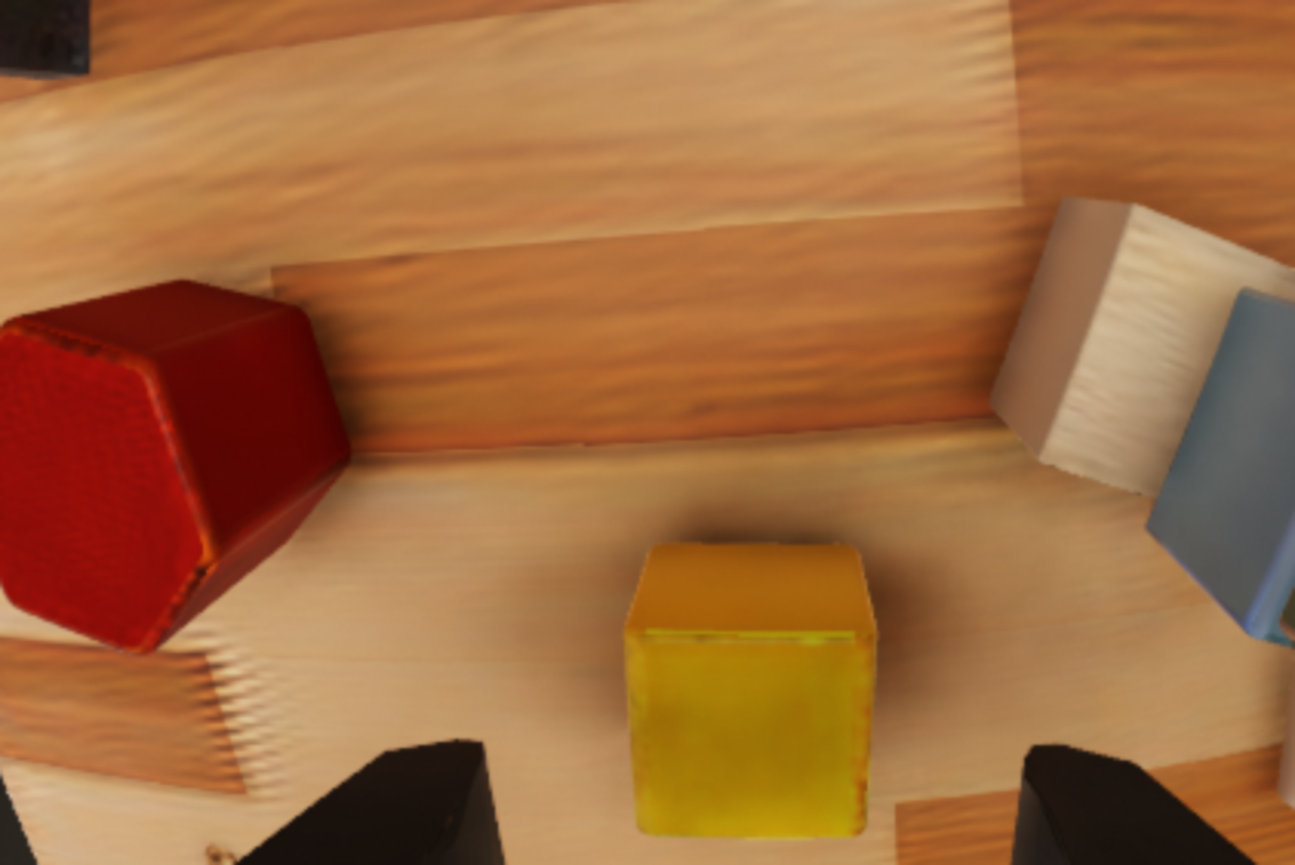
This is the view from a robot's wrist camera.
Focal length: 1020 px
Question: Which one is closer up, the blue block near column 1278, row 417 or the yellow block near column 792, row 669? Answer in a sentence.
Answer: Comparing the blue block near column 1278, row 417 and the yellow block near column 792, row 669, the smaller distance from the camera belongs to the blue block.

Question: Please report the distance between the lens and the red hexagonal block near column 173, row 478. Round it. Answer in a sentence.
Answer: The depth of the red hexagonal block near column 173, row 478 is 9cm.

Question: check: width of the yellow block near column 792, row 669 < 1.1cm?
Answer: no

